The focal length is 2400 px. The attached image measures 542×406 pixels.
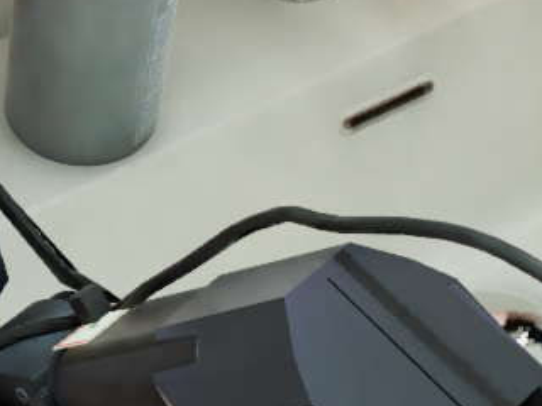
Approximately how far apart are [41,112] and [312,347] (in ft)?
1.59

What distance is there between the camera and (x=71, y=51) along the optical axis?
1055 millimetres

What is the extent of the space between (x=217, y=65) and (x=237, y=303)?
52.4cm

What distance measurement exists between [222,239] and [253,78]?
1.644 feet

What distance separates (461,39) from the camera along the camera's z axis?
1221 millimetres

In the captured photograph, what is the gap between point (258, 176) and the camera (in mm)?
1162

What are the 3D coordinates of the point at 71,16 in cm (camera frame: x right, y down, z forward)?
(-8.6, -8.1, 103.9)

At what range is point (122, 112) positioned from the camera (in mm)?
1088

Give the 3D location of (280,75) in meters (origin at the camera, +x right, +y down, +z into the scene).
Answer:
(0.005, -0.062, 1.168)

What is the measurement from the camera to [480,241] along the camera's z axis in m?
0.58

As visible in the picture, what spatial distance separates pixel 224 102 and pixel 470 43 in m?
0.15

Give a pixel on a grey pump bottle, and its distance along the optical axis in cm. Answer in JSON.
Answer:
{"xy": [112, 9], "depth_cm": 103.5}

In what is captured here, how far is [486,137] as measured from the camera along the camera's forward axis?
1.25 meters

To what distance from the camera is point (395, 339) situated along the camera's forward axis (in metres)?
0.64

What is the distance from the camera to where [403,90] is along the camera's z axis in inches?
47.44

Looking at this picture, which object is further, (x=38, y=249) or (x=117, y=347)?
(x=38, y=249)
